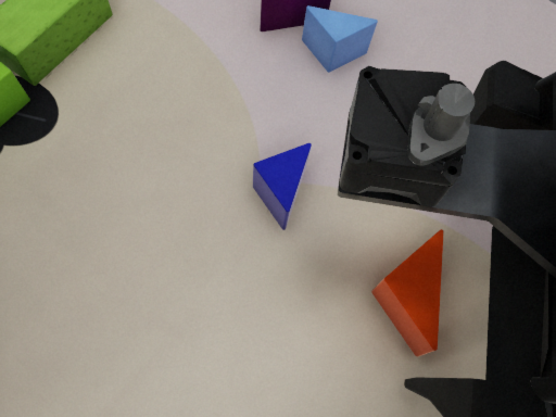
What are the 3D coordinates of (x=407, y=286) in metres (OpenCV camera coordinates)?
(0.056, 0.034, 0.245)

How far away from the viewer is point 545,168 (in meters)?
0.15

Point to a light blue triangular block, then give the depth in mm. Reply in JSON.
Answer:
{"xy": [332, 33], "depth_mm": 288}

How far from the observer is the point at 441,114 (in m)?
0.11

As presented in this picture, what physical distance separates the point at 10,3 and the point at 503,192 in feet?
0.84

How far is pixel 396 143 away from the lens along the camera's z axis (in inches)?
4.87

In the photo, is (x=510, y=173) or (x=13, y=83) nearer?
(x=510, y=173)

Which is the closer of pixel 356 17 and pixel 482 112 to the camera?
pixel 482 112

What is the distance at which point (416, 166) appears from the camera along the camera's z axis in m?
0.12

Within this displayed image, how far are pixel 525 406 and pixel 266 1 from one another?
22.7cm

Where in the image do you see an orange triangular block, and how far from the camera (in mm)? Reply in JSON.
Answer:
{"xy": [399, 299], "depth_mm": 243}

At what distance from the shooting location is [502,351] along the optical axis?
16.4 centimetres

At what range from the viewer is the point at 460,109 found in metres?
0.11

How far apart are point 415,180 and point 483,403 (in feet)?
0.25

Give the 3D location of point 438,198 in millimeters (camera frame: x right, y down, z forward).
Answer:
(38, -2, 135)

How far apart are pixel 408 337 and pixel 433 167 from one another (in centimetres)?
15.2

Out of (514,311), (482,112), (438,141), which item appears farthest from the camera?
(482,112)

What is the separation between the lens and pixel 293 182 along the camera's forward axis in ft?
0.85

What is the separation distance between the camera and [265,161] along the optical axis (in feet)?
0.86

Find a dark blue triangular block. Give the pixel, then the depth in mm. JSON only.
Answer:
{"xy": [278, 176], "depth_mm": 260}
